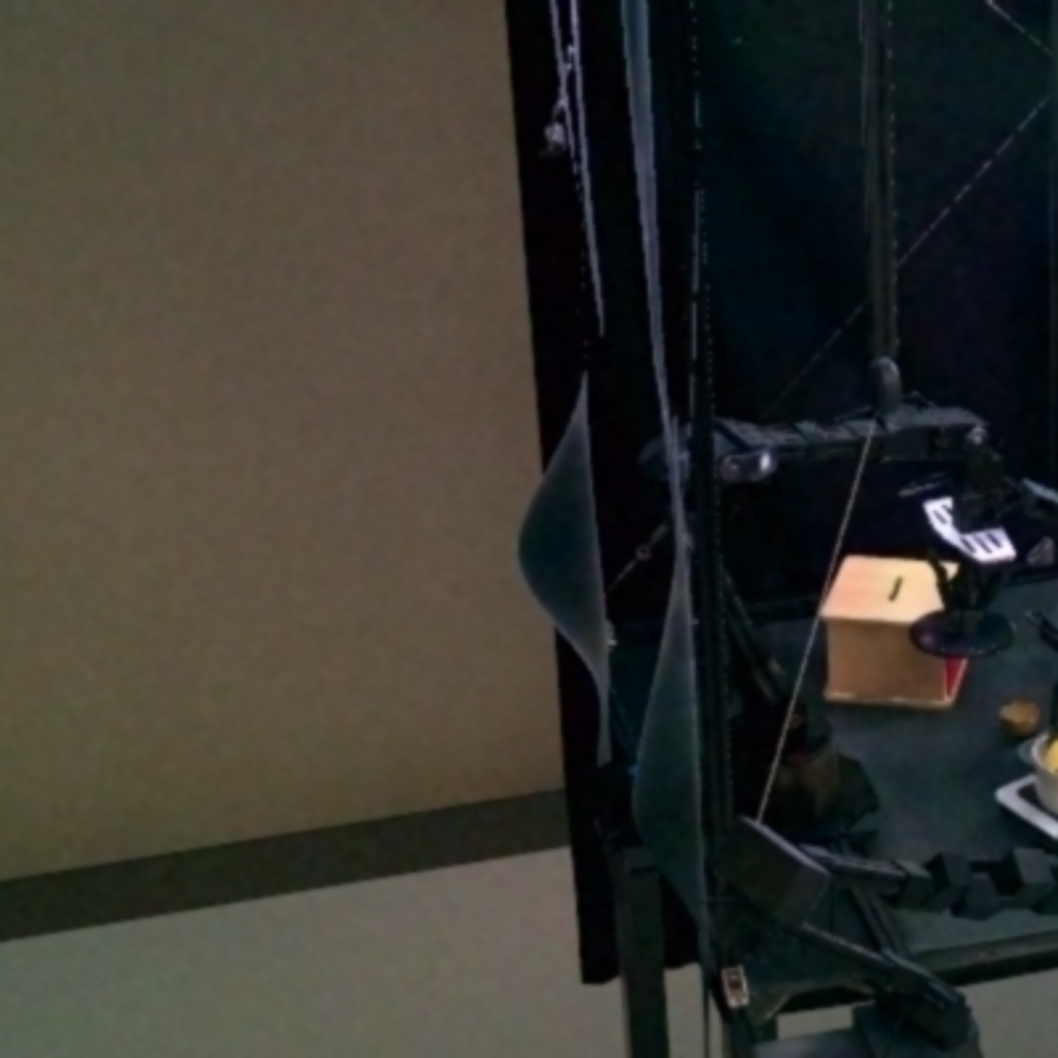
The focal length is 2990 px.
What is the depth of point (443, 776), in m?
4.50
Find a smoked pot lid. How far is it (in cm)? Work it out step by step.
Pixel: (945, 636)
Edge pixels: (910, 633), (1015, 633)
Apparent size = 1015 − 910 = 105 px
Real size ≈ 11.3 cm
Depth = focal length × real size / apparent size = 2990 × 11.3 / 105 = 321.8 cm
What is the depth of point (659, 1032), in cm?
378.2
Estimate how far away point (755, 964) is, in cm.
297.6
